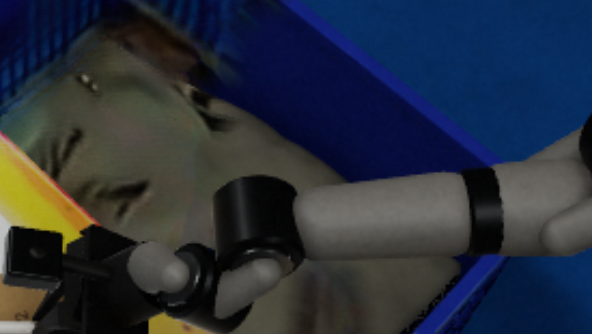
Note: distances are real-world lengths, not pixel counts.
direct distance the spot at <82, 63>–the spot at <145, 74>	0.11 m
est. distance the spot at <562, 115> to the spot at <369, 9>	0.37 m
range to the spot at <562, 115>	2.35 m
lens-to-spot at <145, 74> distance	2.17 m
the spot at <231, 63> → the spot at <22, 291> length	0.93 m
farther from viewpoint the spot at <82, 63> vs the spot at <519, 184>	the spot at <82, 63>
